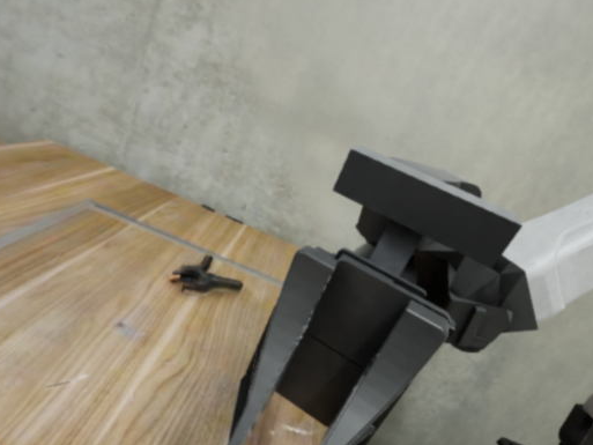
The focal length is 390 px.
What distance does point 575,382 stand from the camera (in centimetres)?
97.5

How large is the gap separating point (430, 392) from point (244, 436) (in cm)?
98.2

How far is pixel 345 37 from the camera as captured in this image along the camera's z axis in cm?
81.1

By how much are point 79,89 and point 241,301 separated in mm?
655

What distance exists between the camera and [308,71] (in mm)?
832

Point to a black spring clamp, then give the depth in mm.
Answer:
(192, 281), 587 mm

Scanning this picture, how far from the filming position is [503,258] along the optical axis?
0.994ft

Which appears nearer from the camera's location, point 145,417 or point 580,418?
point 145,417

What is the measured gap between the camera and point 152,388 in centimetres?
38.1

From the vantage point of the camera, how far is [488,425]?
1027 mm

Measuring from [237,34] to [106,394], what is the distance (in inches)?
28.78

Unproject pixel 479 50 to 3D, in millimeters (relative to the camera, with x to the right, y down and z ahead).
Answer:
(348, -330, 803)

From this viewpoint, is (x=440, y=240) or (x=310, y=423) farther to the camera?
(x=310, y=423)

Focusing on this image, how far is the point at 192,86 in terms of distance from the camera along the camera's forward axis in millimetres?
855

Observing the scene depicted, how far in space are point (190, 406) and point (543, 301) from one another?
1.080 feet

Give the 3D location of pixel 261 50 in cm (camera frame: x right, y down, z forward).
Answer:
(-7.7, -35.7, 82.7)

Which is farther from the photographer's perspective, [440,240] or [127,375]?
[127,375]

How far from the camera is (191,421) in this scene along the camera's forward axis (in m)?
0.37
